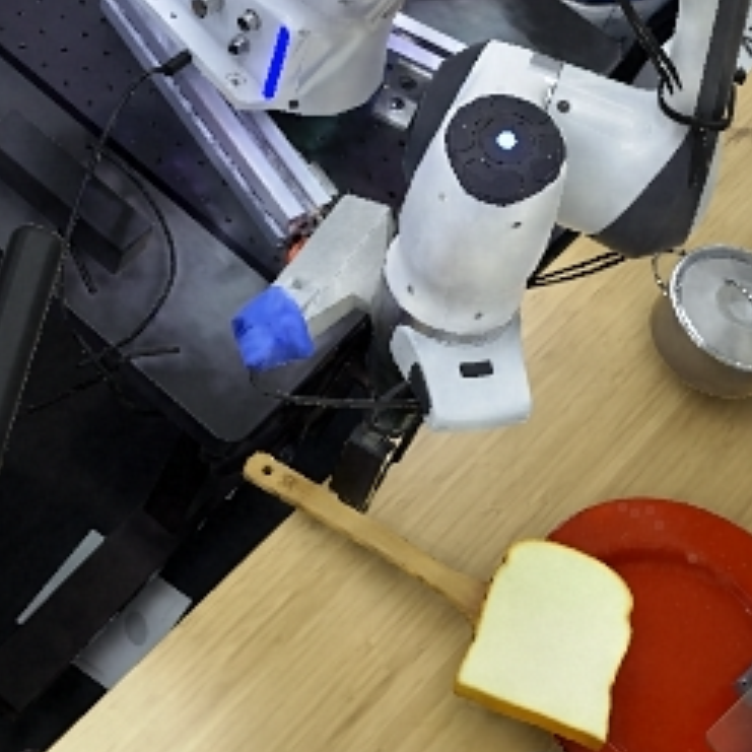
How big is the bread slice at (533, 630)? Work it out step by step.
Physical size ≈ 10.5 cm
Edge pixels: (478, 610), (620, 663)
Apparent size = √((620 − 478)² + (663 − 610)²) = 152 px
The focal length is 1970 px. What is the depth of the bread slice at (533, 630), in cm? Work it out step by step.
Distance from the camera = focal length × physical size / apparent size = 1970 × 10.5 / 152 = 136.1 cm
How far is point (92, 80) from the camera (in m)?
1.63
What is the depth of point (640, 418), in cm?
158.0
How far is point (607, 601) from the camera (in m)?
1.41
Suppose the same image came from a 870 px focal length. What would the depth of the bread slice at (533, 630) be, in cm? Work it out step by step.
Distance from the camera = focal length × physical size / apparent size = 870 × 10.5 / 152 = 60.1 cm
